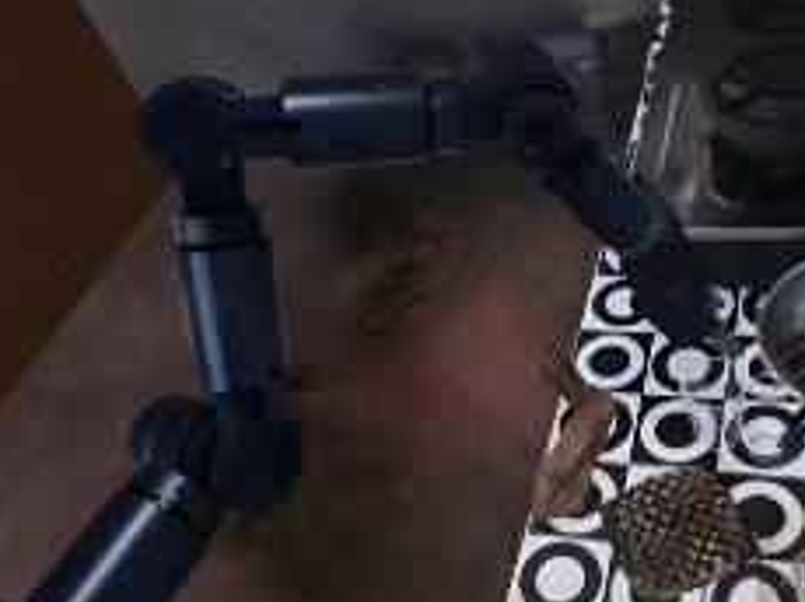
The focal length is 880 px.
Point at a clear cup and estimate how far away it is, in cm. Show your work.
Pixel: (719, 379)
Edges: (712, 357), (712, 447)
Size in pixels = 447 − 357 = 90 px
Actual size ≈ 10.0 cm
Distance from the camera = focal length × actual size / size in pixels = 880 × 10.0 / 90 = 97.8 cm
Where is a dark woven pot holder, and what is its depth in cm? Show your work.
Pixel: (708, 537)
Edges: (616, 561), (734, 502)
Size in pixels = √((734 − 616)² + (561 − 502)²) = 132 px
Actual size ≈ 14.0 cm
Distance from the camera = focal length × actual size / size in pixels = 880 × 14.0 / 132 = 93.3 cm
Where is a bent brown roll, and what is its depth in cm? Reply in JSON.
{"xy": [561, 467], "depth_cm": 96.5}
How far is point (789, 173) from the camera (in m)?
1.122
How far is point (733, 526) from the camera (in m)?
0.920
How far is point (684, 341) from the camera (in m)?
0.777
